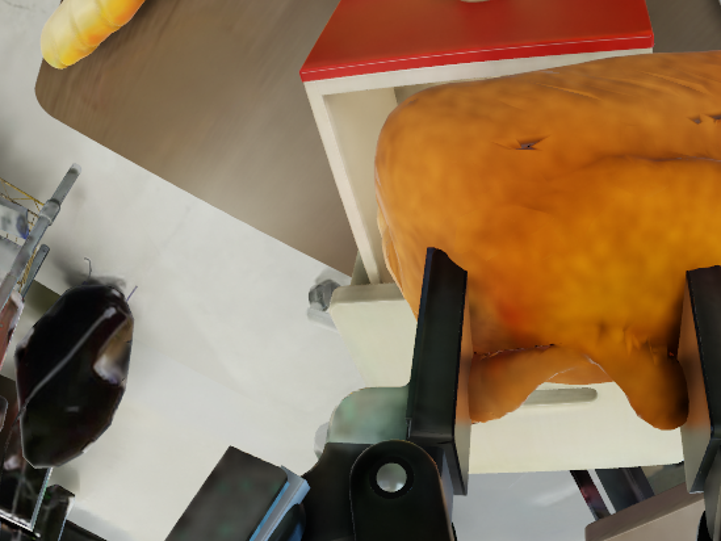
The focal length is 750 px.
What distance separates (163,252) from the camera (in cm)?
164.5

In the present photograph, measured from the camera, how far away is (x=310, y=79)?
0.240 meters

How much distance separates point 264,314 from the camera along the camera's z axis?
174.4 centimetres

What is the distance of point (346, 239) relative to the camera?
0.433m

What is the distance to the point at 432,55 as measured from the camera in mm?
224

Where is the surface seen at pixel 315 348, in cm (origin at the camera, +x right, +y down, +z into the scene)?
(-11.1, 18.8, 181.1)

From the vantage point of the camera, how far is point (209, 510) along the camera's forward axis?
93 millimetres

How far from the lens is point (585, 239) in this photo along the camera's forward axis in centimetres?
11.1

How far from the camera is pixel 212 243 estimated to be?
158.7cm

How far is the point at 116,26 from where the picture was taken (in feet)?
1.062
